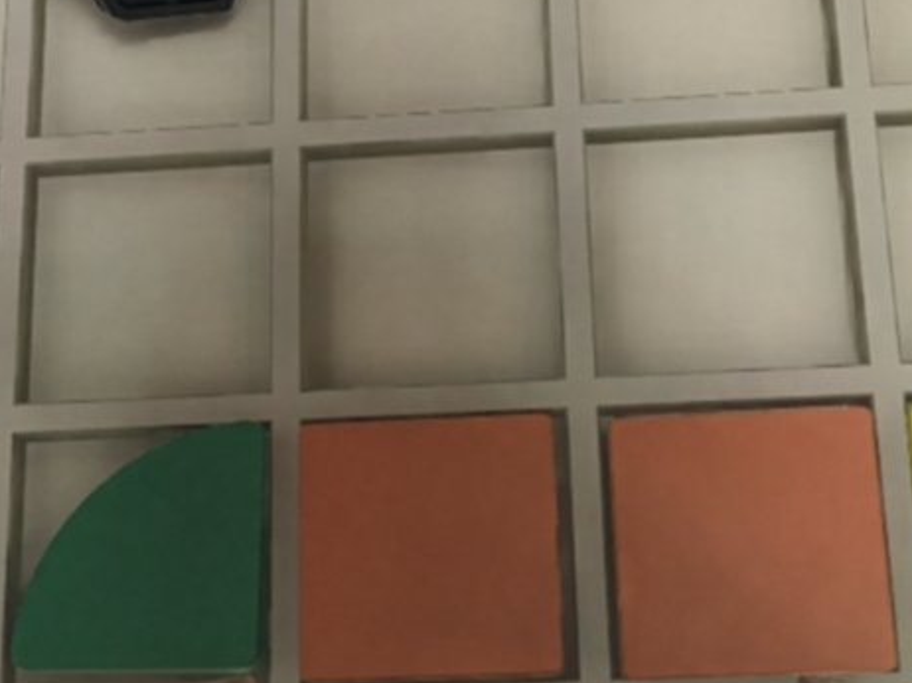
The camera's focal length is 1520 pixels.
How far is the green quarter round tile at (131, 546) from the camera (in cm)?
15.3
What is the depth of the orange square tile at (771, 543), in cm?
14.1
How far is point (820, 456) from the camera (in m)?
0.14
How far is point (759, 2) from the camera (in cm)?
16.3
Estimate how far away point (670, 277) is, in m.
0.16
